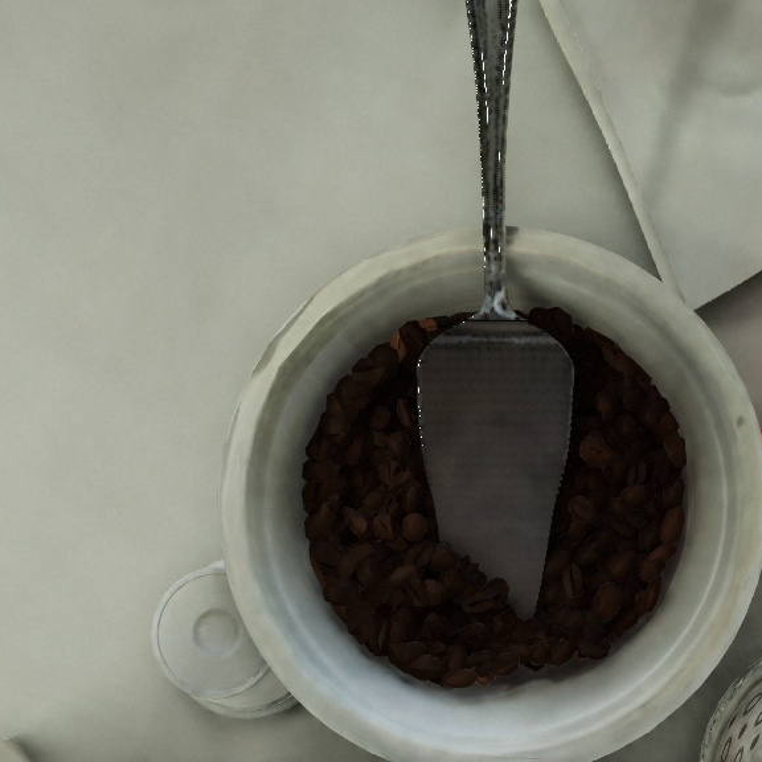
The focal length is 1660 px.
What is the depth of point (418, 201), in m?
0.54
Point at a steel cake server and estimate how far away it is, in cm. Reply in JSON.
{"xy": [511, 376], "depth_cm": 49.3}
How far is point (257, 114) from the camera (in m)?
0.54
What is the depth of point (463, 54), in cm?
54.2
